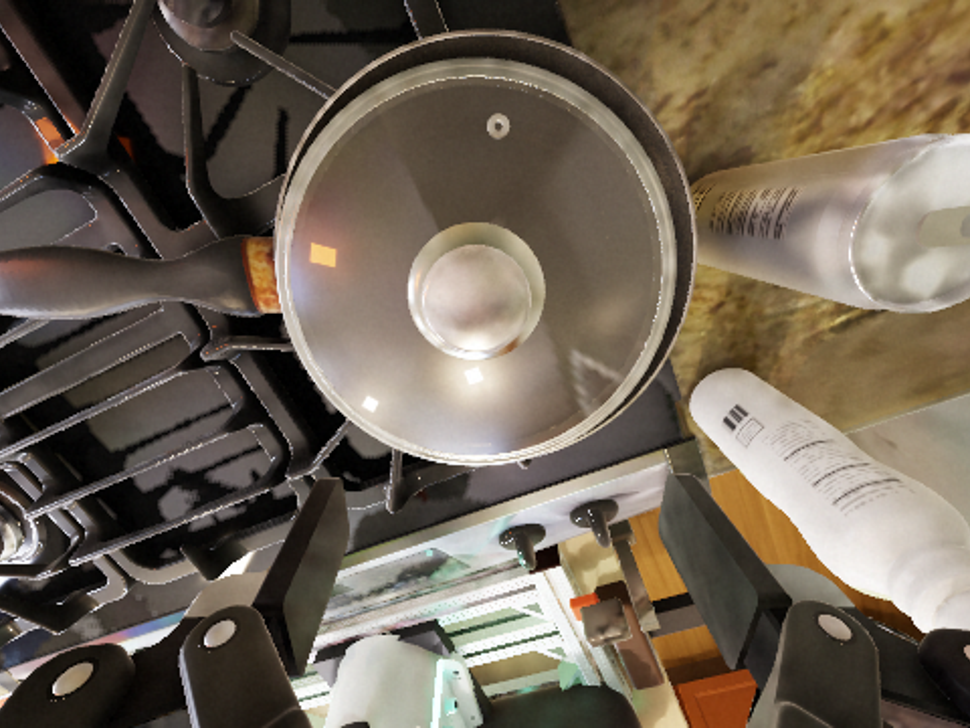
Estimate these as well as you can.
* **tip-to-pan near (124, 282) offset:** 17.9 centimetres to the left / 3.7 centimetres up / 9.7 centimetres forward
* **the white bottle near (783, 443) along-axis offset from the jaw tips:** 8.5 centimetres
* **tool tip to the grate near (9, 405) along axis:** 18.1 centimetres
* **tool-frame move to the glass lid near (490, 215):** 0.4 centimetres to the left / 6.8 centimetres up / 8.5 centimetres forward
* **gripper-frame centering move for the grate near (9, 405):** 37.0 centimetres to the left / 7.5 centimetres down
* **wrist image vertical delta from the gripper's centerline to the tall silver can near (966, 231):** 6.6 centimetres up
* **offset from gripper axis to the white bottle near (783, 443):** 15.2 centimetres to the right / 4.6 centimetres down
